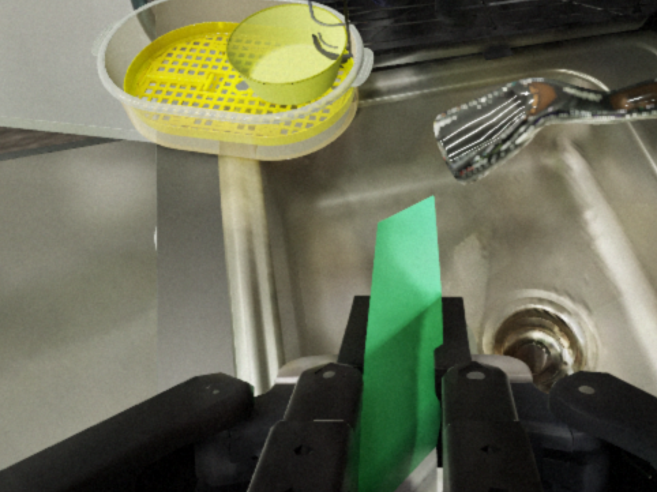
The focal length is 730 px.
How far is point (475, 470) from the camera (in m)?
0.094
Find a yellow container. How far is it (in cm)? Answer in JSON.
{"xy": [165, 44], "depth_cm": 77.5}
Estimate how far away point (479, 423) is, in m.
0.105
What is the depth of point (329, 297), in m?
0.745
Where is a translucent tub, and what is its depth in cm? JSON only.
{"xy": [222, 126], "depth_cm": 66.3}
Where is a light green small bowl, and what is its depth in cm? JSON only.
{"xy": [269, 49], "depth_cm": 76.3}
